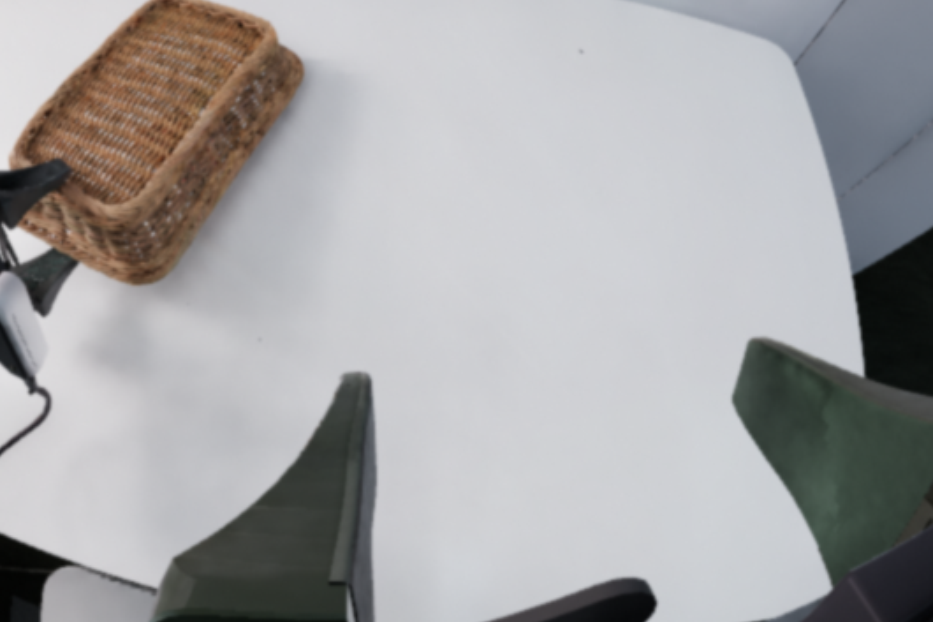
Determine how far the end effector tips are from the brown wicker basket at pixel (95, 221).
0.367 m
Check the distance from my fingertips to the spot at pixel (141, 272).
0.369 m
